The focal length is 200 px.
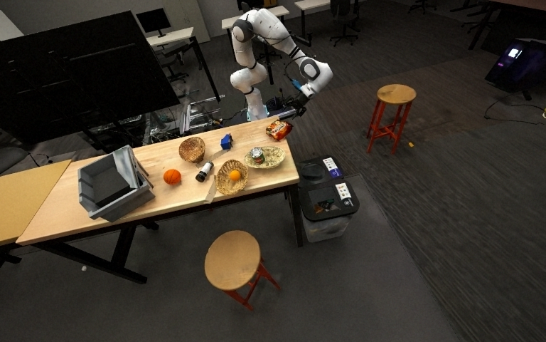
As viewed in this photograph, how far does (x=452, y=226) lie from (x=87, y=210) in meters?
2.54

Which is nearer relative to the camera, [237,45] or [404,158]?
[237,45]

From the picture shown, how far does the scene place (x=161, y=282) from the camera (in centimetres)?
179.6

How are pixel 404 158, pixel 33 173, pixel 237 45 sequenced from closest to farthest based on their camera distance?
pixel 237 45
pixel 33 173
pixel 404 158

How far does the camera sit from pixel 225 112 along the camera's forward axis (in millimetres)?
1784

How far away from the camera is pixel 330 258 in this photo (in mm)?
1708

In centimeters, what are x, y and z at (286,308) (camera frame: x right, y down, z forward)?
(10.5, 104.1, 152.6)

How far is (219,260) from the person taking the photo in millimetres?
1156

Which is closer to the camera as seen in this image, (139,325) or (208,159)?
(208,159)

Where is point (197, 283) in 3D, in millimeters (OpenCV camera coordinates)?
(-654, 973, 1741)

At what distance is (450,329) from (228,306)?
1.54m

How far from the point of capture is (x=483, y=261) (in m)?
1.53

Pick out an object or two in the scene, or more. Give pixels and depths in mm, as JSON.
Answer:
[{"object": "noodle packet", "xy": [279, 128], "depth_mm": 1275}, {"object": "grey plastic storage bin", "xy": [106, 163], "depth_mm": 1149}, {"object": "waste bin", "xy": [311, 167], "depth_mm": 1809}, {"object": "pale yellow basket", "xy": [265, 164], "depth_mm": 1133}, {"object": "stool", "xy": [244, 257], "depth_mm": 1144}]

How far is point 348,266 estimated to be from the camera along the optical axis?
164.6 cm

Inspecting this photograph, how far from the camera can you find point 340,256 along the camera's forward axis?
5.589ft

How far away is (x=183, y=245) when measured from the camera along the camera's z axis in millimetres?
1994

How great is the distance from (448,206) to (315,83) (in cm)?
175.6

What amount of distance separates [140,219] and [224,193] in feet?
1.73
